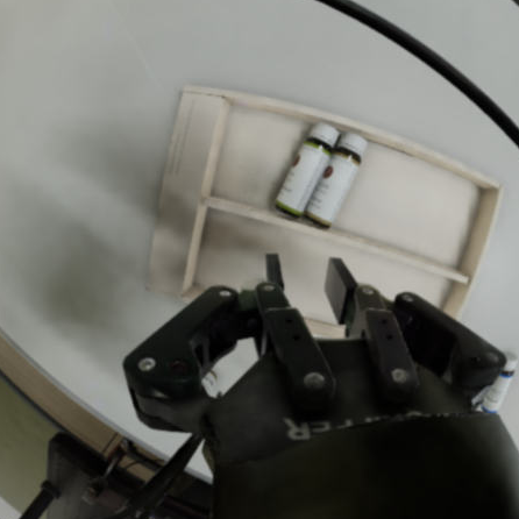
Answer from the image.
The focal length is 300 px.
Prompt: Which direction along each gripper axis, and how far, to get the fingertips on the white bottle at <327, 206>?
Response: 2.9 cm to the right, 2.2 cm up and 6.6 cm forward.

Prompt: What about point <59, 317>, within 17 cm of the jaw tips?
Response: No.

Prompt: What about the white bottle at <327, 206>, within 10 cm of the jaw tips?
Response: Yes.

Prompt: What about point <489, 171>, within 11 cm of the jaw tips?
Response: No.

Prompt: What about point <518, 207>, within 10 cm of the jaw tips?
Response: No.

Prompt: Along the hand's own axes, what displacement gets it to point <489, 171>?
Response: 19.5 cm to the right, 6.6 cm up and 7.6 cm forward.

